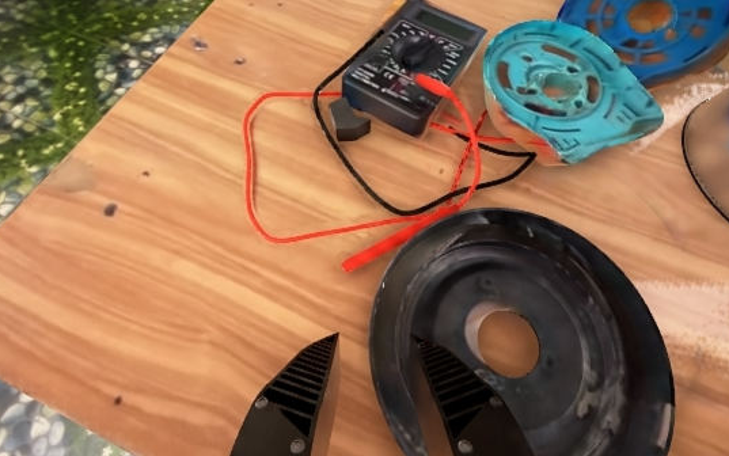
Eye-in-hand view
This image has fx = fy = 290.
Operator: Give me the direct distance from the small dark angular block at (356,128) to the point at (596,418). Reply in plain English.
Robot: approx 0.226 metres
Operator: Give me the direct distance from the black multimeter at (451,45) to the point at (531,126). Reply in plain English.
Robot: approx 0.093 metres
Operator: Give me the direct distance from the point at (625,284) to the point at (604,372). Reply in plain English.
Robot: approx 0.051 metres
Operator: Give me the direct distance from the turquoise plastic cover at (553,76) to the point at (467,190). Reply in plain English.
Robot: approx 0.120 metres
